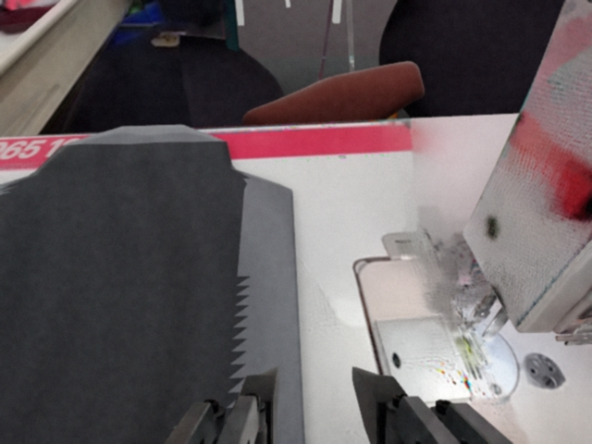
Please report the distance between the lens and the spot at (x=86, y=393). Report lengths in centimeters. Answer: 23.8 centimeters or so.
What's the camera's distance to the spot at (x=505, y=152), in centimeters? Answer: 17.0 centimeters from the camera.
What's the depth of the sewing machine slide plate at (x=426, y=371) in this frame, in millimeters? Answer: Looks like 256 millimeters.
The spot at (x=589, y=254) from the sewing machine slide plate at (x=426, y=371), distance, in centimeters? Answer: About 15.7 centimeters apart.
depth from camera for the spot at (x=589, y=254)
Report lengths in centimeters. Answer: Around 12.9 centimeters.
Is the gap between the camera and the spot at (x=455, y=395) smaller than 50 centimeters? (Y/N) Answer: Y.
